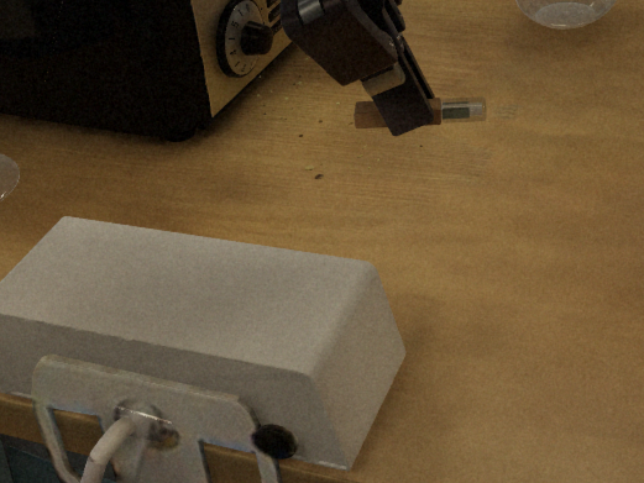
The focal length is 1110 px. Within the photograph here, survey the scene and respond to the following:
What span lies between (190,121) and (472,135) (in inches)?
6.84

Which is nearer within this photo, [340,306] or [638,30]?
[340,306]

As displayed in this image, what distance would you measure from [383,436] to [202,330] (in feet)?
0.303

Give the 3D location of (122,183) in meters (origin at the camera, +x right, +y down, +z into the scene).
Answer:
(-0.122, -0.035, 0.672)

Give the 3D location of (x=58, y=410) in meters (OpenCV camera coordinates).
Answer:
(-0.124, 0.080, 0.518)

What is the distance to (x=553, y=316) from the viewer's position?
0.531 meters

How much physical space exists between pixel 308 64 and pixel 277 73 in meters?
0.023

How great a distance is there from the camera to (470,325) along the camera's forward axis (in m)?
0.533

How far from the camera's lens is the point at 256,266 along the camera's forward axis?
1.625 feet

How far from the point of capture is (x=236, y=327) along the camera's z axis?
46.2 centimetres

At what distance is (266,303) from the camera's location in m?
0.473

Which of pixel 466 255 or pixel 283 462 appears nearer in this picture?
pixel 283 462

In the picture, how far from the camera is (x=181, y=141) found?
27.64 inches

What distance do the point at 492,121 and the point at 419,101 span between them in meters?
0.182

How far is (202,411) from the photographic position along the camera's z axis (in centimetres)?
46.8

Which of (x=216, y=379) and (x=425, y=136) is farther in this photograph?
(x=425, y=136)

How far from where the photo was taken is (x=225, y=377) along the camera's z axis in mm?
457
